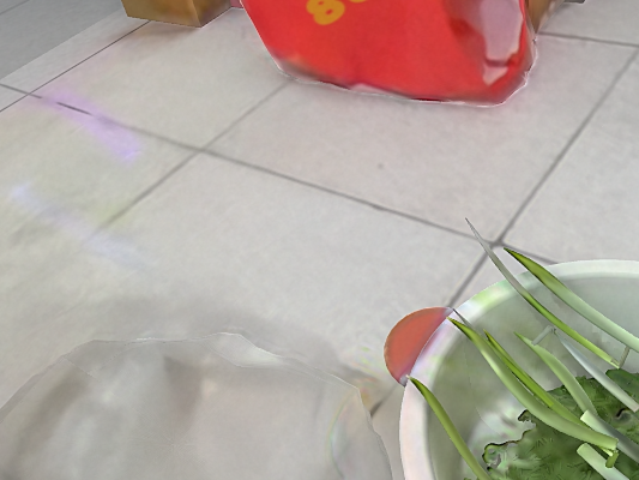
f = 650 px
The z-distance from the camera to the green onion at x=532, y=268 is 43.9 cm.
The segment joining the point at x=525, y=36 and the green onion at x=532, y=268 has a length of 47.5 cm.
Looking through the camera, the point at x=72, y=286 is about 68.5 cm away.
Looking at the point at x=297, y=336 and the point at x=525, y=36, the one further back is the point at x=525, y=36.
The point at x=512, y=173 has a depth from the camera of 68.3 cm.
The z-distance from the camera to the point at x=300, y=195 is 72.5 cm.
